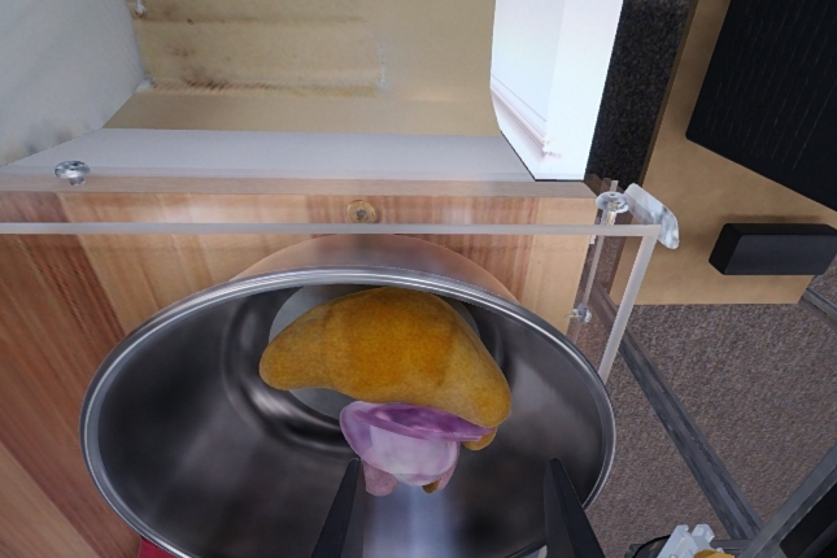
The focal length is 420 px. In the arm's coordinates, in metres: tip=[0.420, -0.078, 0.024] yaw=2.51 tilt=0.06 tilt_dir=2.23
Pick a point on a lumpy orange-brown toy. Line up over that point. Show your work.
Lumpy orange-brown toy: at (410, 353)
Spot straight below the gripper: (452, 446)
Gap right in the picture ≈ -0.011 m
Gap up in the picture ≈ 0.032 m
Picture right, in the arm's axes = (cos(yaw), sin(yaw)) = (cos(2.51), sin(2.51)) = (-0.807, 0.590)
Picture up, in the arm's axes = (-sin(yaw), cos(yaw)) = (-0.590, -0.807)
Move = gap right × picture right + gap up × picture up = -0.011 × (-0.807, 0.590) + 0.032 × (-0.590, -0.807) = (-0.010, -0.032) m
Goal = tip + move = (0.420, -0.078) + (-0.010, -0.032) = (0.410, -0.110) m
Distance to move = √((-0.010)² + (-0.032)²) = 0.034 m
Already lined up (within 0.02 m)? 0.034 ≥ 0.02, so no
